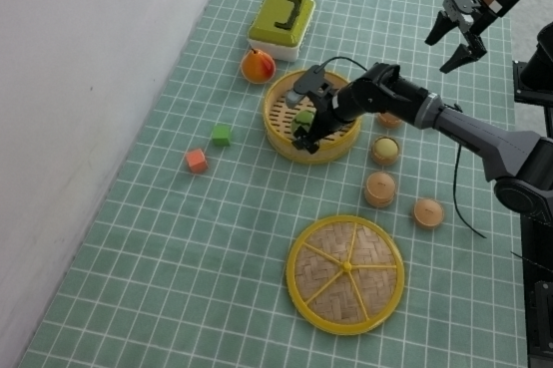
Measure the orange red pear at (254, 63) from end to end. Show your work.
Actual size ≈ 7.8 cm
Edge pixels: (246, 55), (270, 79)
Size in the image = sqrt((270 - 246)^2 + (79 - 55)^2) = 34 px
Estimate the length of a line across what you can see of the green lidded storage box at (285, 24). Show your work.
Actual size ≈ 13.2 cm
Edge pixels: (257, 14), (307, 33)
Size in the image = sqrt((307 - 257)^2 + (33 - 14)^2) = 53 px
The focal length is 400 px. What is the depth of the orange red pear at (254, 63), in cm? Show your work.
Depth = focal length * actual size / size in the image = 400 * 7.8 / 34 = 91.8 cm
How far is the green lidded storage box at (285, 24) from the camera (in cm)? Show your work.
Depth = focal length * actual size / size in the image = 400 * 13.2 / 53 = 99.6 cm
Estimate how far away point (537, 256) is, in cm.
127.8
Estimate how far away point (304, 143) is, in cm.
71.6
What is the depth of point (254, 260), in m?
0.755
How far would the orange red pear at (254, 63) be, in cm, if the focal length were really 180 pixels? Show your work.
Depth = focal length * actual size / size in the image = 180 * 7.8 / 34 = 41.3 cm
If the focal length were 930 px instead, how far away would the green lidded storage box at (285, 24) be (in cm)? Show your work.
Depth = focal length * actual size / size in the image = 930 * 13.2 / 53 = 231.6 cm
